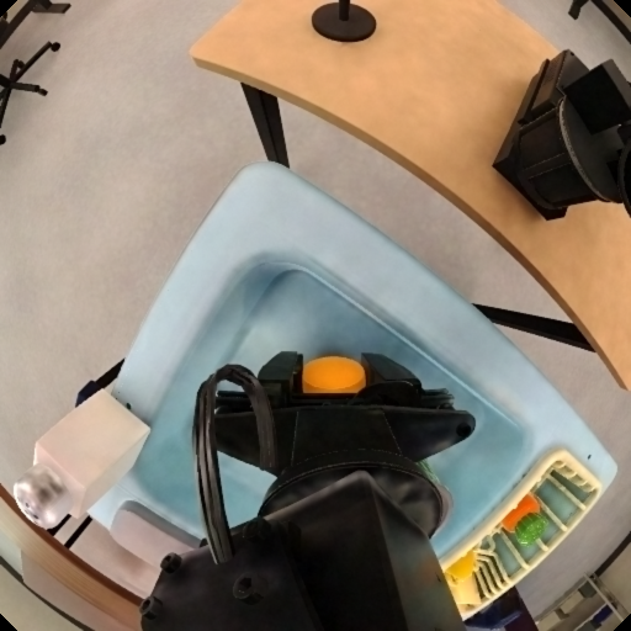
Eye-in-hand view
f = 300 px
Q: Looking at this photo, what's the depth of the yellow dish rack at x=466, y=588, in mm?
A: 174 mm.
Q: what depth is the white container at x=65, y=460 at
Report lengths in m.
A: 0.079 m.
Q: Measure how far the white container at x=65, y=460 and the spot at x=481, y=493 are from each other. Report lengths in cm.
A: 23.4 cm.
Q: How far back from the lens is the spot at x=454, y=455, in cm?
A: 19.5 cm.
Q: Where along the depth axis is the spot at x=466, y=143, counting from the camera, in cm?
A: 24.0 cm.
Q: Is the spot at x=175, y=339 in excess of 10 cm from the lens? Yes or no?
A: Yes.
